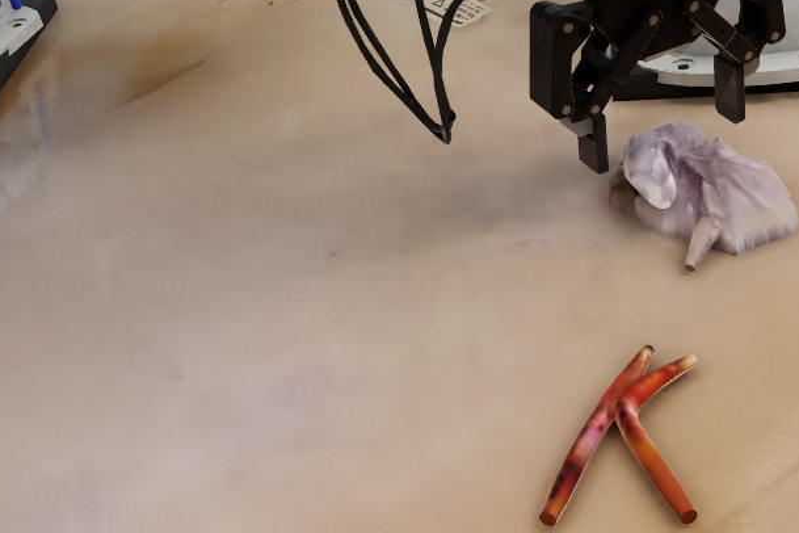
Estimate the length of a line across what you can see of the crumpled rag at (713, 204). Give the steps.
Real span ≈ 9.6 cm
Edge pixels: (632, 136), (761, 245)
Span in the image = √((761 − 632)² + (245 − 136)²) = 169 px
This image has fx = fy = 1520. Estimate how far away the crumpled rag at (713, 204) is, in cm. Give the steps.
Distance = focal length × real span / span in the image = 1520 × 9.6 / 169 = 86.3 cm
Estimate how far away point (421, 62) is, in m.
1.06
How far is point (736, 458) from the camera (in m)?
0.68
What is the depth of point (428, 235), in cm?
86.7
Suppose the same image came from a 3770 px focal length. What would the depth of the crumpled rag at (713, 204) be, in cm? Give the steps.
Distance = focal length × real span / span in the image = 3770 × 9.6 / 169 = 214.2 cm
